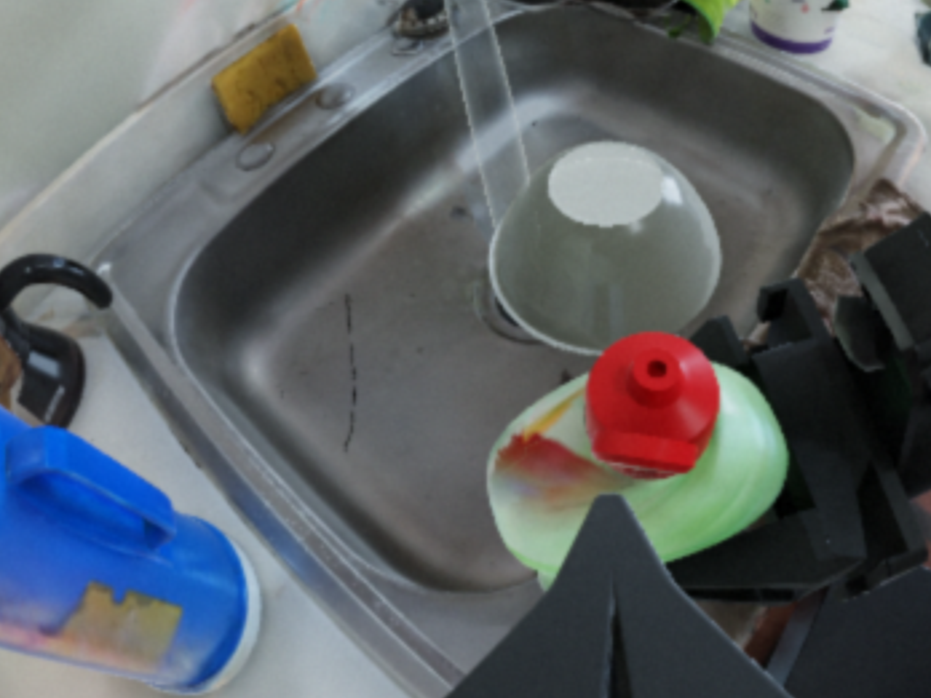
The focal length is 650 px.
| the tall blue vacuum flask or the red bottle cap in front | The red bottle cap |
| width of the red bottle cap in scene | 26 mm |
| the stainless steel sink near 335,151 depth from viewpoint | 605 mm |
